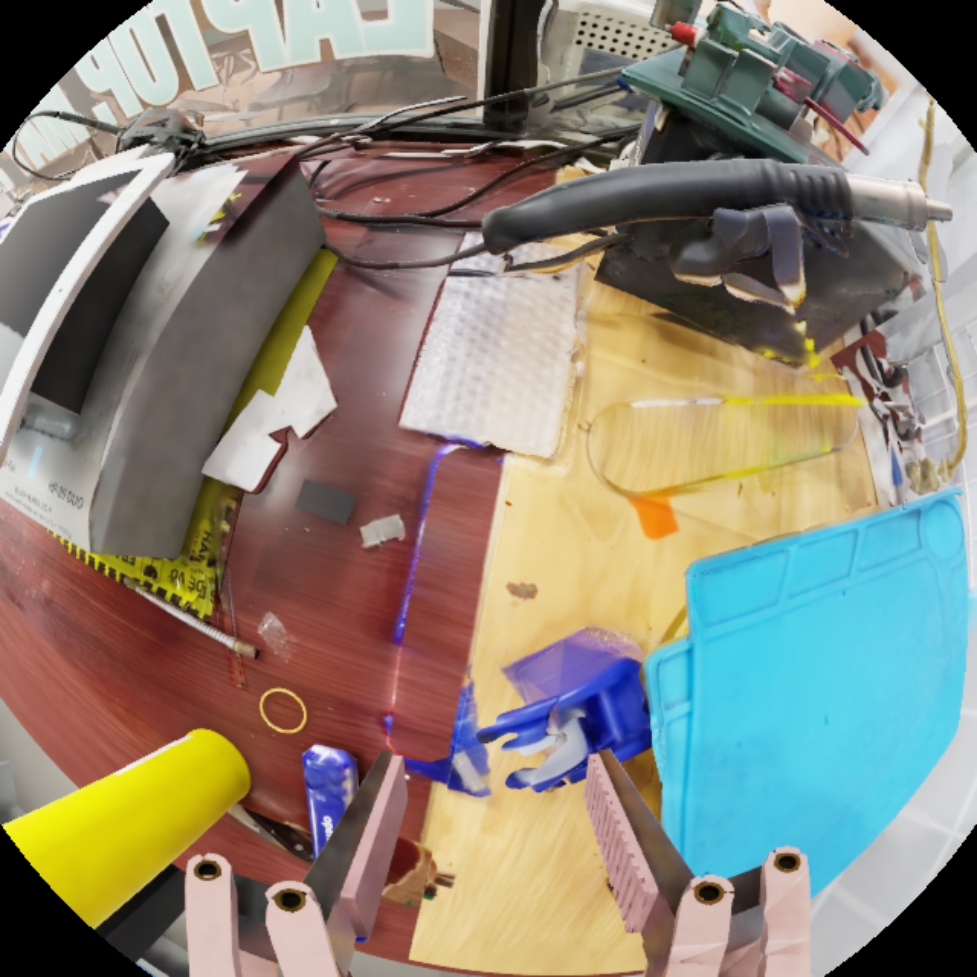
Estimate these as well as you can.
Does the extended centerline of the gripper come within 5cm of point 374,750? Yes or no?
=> no
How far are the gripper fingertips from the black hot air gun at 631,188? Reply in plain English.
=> That's about 23.6cm.
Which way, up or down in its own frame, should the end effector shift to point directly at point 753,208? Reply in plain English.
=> For pointing at point 753,208, the required vertical shift in the gripper's own frame is up.
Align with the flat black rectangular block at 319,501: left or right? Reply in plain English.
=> I'm going with left.
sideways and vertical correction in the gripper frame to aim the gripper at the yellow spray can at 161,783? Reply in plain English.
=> Aligning the claw with the yellow spray can at 161,783 in the end effector's frame takes 18.9cm to the left and 7.7cm down.
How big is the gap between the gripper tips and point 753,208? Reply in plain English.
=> approx 23.7cm
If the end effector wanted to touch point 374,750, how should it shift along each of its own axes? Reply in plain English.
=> The hand-frame displacement from the fingertips to point 374,750 is 7.7cm to the left, 7.8cm down and 11.8cm forward.
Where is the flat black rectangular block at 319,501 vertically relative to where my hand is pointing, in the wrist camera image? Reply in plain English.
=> Approximately 8.6cm up.
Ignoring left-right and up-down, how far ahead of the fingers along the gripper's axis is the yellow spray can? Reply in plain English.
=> The yellow spray can is 3.0cm ahead.
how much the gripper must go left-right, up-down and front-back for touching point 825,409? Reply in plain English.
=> Travel 30.4cm to the right, 16.7cm up and 16.7cm forward.
